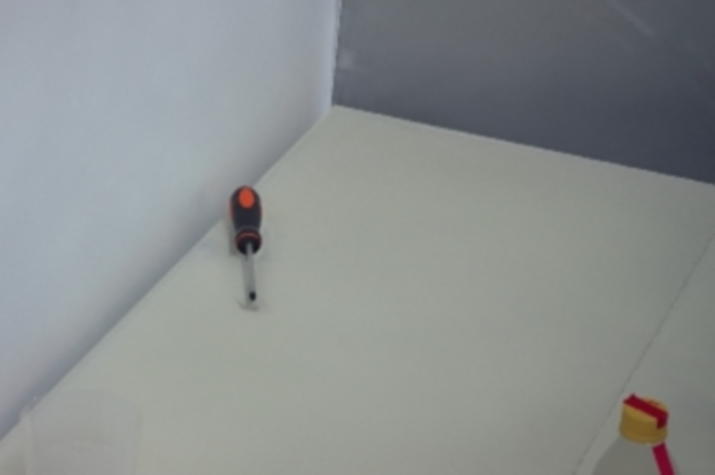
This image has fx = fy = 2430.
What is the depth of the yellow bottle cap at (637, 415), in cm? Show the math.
Physical size ≈ 2.9 cm
Edges: (621, 412), (666, 421)
Apparent size = sqrt((666 - 621)^2 + (421 - 412)^2) = 46 px
Distance = focal length * physical size / apparent size = 2430 * 2.9 / 46 = 153.2 cm
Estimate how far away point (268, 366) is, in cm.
190.1
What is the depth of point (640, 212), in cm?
216.3
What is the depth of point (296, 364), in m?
1.91
